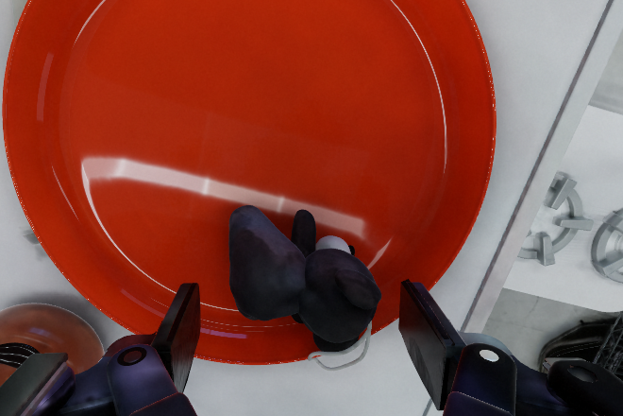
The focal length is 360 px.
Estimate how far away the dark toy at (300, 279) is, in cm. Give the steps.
True size ≈ 6.5 cm
Edges: (229, 231), (371, 328)
Size in the image = √((371 - 229)² + (328 - 231)²) = 172 px
Distance = focal length × true size / size in the image = 360 × 6.5 / 172 = 13.6 cm
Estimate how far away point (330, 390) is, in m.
0.190
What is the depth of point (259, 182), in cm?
15.6
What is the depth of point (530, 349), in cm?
115.0
